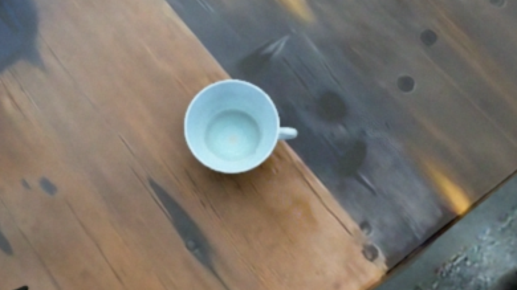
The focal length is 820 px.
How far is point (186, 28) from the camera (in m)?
0.864
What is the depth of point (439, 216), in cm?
80.3
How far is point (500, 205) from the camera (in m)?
1.455
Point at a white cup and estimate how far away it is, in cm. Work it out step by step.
Pixel: (241, 125)
Edges: (203, 88), (260, 163)
Apparent span = sqrt((260 - 203)^2 + (163 - 88)^2) = 94 px
Physical span ≈ 8.8 cm
Depth = focal length * physical span / apparent span = 820 * 8.8 / 94 = 76.8 cm
